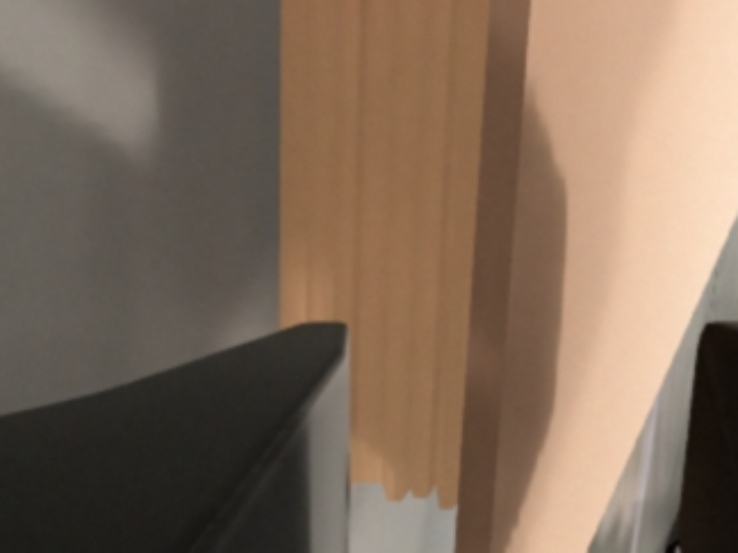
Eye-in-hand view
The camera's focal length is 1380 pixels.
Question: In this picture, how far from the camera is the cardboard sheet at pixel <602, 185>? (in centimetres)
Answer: 9.1 cm

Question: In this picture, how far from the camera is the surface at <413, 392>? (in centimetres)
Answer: 10.0 cm

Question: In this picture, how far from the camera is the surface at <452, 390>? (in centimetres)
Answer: 9.9 cm

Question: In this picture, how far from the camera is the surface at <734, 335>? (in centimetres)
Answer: 6.8 cm

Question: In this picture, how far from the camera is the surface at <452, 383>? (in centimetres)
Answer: 9.8 cm

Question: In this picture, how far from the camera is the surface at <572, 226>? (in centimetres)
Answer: 8.3 cm

